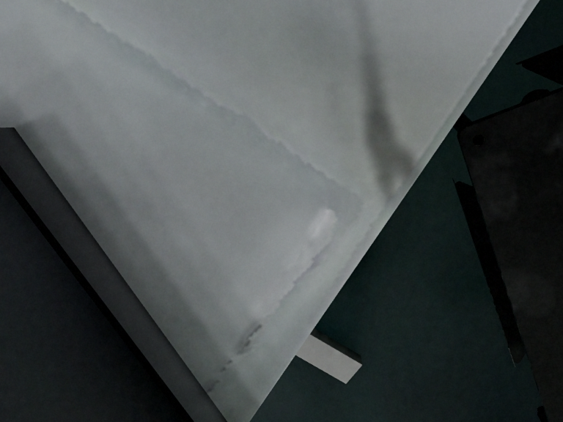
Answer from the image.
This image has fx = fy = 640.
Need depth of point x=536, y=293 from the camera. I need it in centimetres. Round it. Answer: 76 cm.
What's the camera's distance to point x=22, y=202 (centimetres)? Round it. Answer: 21 cm.
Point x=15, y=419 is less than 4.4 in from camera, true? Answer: No.
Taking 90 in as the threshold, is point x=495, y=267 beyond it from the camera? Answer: No.
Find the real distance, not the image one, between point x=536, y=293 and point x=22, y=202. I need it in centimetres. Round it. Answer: 69 cm.
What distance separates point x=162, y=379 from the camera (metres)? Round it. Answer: 0.23 m.
